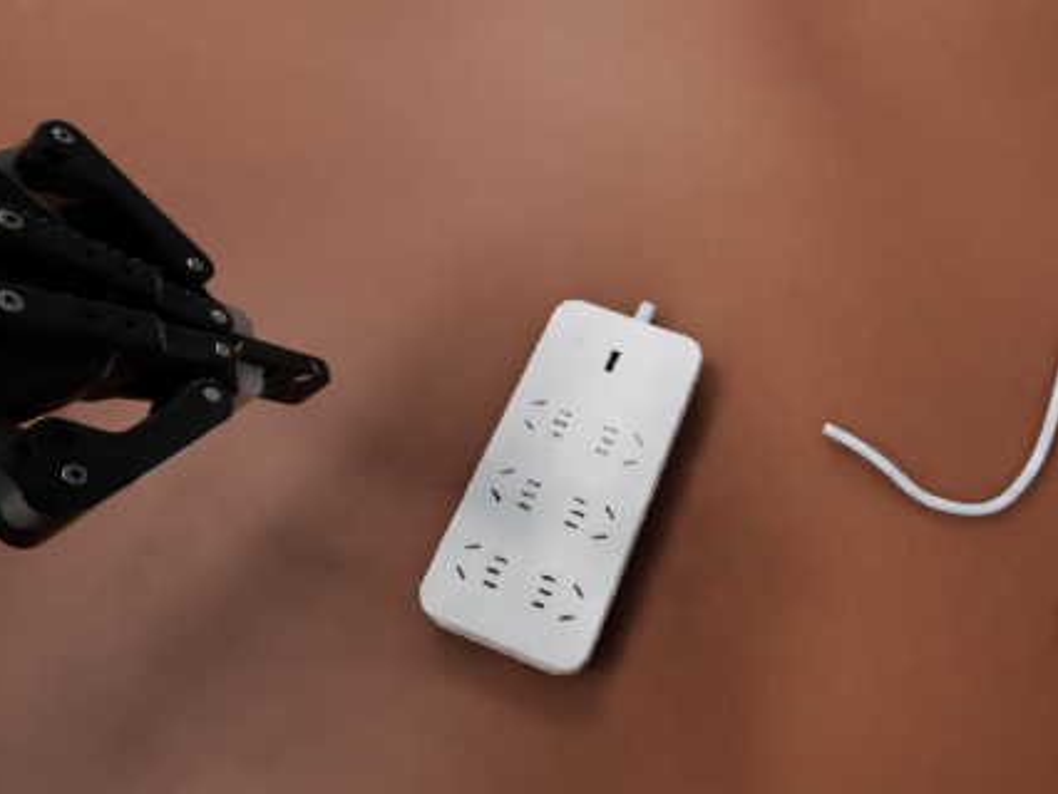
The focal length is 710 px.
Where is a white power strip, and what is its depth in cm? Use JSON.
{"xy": [488, 574], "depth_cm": 34.1}
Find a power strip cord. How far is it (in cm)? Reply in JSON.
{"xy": [840, 437], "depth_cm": 38.2}
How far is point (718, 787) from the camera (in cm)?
32.8
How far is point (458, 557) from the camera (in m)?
0.344
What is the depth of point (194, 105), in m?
0.490
